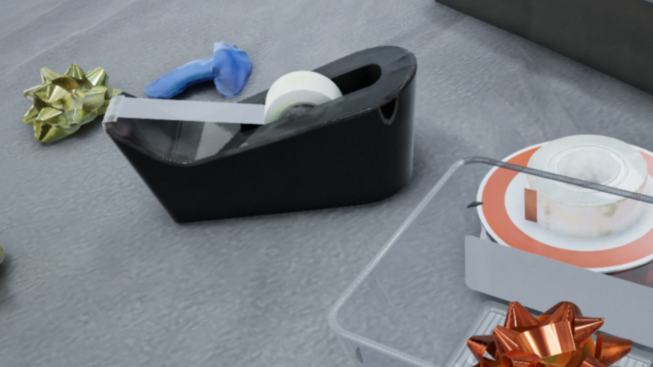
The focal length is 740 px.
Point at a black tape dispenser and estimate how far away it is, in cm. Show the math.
Location: (283, 163)
Endpoints: (132, 168), (414, 117)
Apparent size = sqrt((414 - 132)**2 + (168 - 117)**2) = 287 px
Actual size ~ 14.6 cm
Distance = focal length * actual size / apparent size = 740 * 14.6 / 287 = 37.6 cm
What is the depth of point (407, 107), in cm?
37.1
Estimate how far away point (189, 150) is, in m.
0.384
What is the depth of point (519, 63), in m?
0.492
